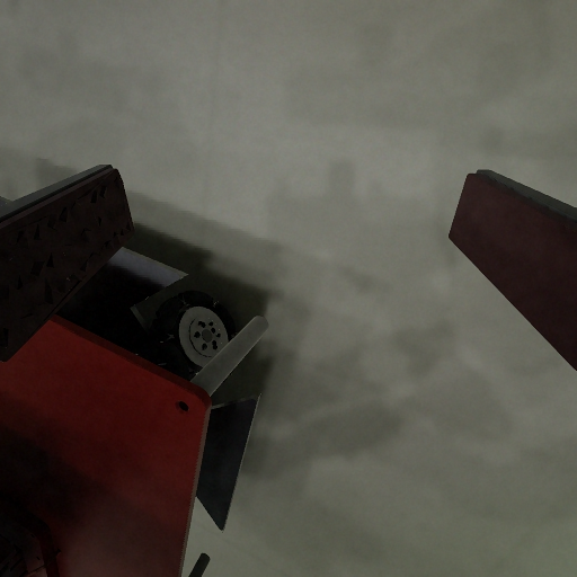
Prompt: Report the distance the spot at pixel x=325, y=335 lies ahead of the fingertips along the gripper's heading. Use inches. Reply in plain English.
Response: Around 10.6 inches forward.

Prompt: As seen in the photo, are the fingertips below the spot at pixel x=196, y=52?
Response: Yes.

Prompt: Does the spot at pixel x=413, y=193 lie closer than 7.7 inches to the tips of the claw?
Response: no

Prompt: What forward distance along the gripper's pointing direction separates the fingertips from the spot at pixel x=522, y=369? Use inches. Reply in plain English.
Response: 7.4 inches forward.

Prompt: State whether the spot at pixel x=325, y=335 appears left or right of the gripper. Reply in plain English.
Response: Easy: right.

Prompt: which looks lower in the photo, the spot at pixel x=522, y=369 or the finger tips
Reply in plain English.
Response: The spot at pixel x=522, y=369 is lower in the photo.

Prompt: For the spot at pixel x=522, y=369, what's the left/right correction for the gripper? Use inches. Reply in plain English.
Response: Probably 11.2 inches right.

